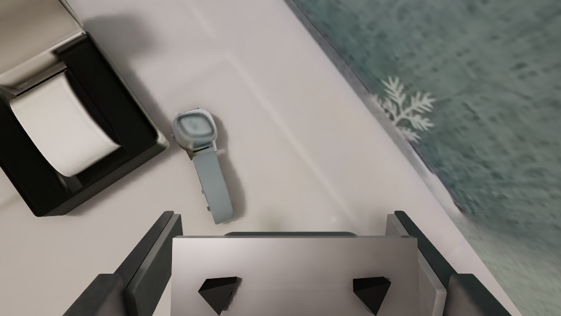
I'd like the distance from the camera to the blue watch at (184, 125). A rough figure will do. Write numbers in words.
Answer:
twenty-seven centimetres
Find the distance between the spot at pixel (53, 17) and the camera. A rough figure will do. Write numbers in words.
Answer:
twenty-five centimetres
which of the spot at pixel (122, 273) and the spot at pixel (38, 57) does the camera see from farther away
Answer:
the spot at pixel (38, 57)
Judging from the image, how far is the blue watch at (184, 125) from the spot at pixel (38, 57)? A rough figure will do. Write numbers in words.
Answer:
eleven centimetres
